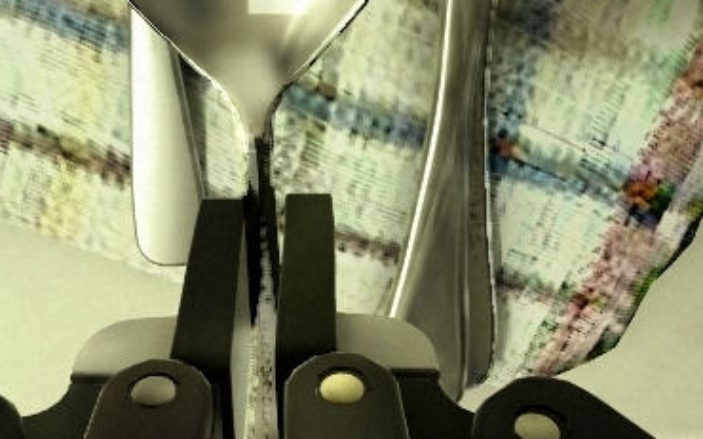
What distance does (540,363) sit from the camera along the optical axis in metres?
0.206

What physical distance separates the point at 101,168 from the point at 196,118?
0.98 inches

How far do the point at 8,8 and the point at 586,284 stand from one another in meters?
0.148

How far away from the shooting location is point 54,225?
0.181 meters

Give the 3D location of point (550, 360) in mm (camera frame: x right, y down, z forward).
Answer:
(50, 36, 206)

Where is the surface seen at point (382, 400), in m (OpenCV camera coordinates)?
(0.003, 0.018, 0.081)

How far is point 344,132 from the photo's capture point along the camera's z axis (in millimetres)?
178

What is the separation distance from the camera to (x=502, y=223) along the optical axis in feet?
0.624

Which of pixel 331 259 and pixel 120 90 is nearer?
pixel 331 259

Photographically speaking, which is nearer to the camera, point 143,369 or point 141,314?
point 143,369

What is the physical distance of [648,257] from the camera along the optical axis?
19.7 cm

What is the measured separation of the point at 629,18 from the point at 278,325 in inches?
4.78

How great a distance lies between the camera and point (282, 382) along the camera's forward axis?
0.302 ft

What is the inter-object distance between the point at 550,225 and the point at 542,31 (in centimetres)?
4.6

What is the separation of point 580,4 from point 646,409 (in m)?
0.109

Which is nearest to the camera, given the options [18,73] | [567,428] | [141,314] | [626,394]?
[567,428]

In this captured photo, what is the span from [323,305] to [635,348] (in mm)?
138

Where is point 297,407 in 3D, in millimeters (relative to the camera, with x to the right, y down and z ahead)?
(-5, 19, 79)

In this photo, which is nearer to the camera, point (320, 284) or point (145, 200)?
point (320, 284)

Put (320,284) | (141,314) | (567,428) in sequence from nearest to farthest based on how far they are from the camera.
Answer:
(567,428) → (320,284) → (141,314)

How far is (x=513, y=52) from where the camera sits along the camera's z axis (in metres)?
0.176

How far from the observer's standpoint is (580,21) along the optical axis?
17.5 cm

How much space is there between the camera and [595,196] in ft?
0.624
